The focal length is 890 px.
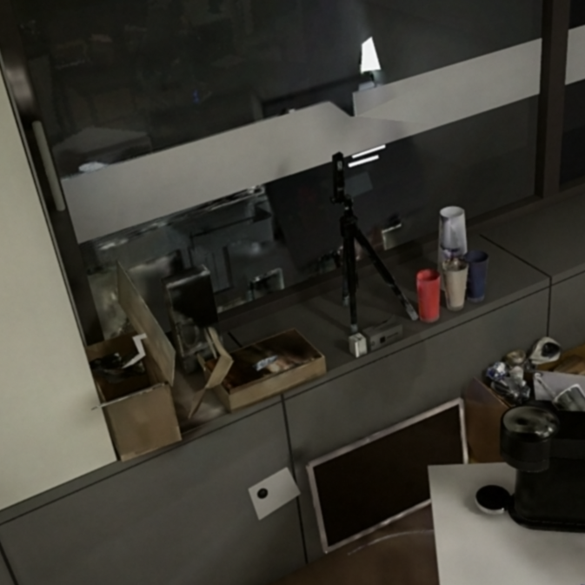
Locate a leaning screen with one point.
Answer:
(386, 461)

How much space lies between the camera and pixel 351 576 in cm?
307.9

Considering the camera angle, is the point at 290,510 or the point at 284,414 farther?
the point at 290,510

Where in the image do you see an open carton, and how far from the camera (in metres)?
(143, 429), 2.517 metres

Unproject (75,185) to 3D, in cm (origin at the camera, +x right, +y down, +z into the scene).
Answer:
(-63.5, -31.2, 261.3)

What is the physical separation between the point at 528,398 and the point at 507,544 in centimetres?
99.5

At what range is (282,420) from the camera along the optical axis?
2784 millimetres

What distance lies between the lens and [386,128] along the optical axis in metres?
3.06

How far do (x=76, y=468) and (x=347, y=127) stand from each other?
139.8cm

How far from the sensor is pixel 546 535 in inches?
86.91

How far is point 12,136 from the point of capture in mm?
1997

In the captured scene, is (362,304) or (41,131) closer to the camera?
(41,131)

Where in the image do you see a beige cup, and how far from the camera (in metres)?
(449, 267), 2.970 metres

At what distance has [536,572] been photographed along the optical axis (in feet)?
6.94

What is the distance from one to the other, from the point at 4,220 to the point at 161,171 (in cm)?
73.4

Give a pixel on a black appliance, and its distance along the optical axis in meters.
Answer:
[536,443], 2.069 meters

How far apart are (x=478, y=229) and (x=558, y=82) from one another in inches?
23.89

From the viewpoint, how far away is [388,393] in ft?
9.72

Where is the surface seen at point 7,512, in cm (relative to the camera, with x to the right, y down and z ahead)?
(-78.5, 60.6, 243.8)

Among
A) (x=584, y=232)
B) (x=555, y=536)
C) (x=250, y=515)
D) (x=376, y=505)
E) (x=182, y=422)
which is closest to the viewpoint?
(x=555, y=536)

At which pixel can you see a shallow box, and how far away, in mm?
(278, 353), 2769 mm

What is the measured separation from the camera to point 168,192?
2767mm

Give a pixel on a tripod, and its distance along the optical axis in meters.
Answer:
(351, 225), 2.763 meters
